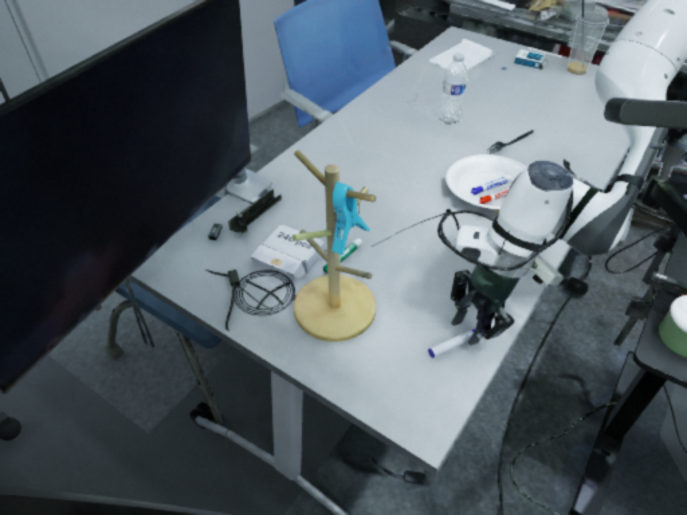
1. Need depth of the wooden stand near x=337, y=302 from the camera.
109.0 cm.
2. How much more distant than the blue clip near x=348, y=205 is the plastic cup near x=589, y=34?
78.5 cm.
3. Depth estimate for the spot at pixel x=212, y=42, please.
93.9 cm.
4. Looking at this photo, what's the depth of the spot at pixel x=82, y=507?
13.5 cm.
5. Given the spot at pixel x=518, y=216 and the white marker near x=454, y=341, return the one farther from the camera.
The white marker near x=454, y=341.
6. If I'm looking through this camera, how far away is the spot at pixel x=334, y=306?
109.7 cm.
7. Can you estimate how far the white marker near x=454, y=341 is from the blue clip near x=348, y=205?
33.8 cm.
